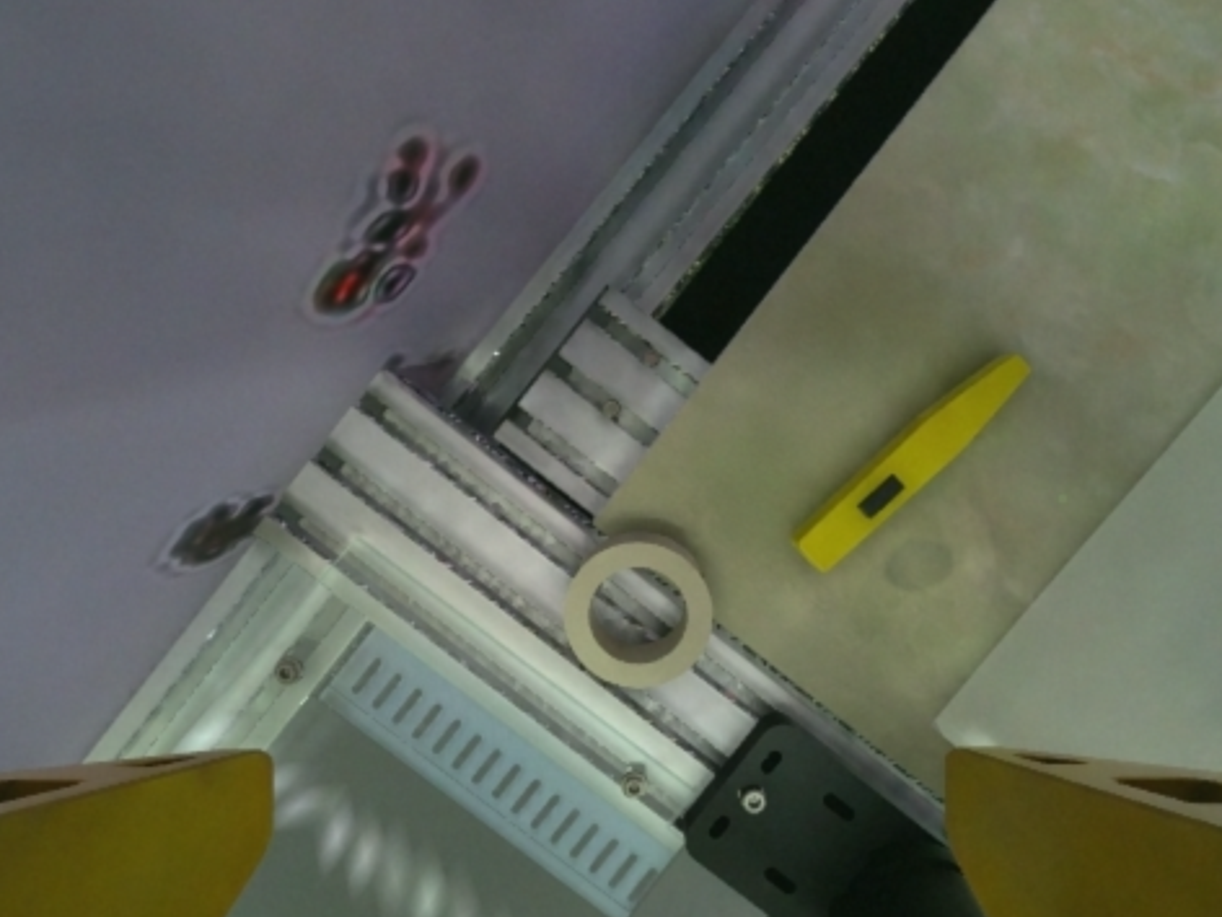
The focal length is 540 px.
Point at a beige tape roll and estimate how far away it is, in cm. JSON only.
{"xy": [677, 646], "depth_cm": 21.7}
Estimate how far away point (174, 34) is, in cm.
9.1
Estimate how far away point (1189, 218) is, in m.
0.235
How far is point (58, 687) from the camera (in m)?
0.191
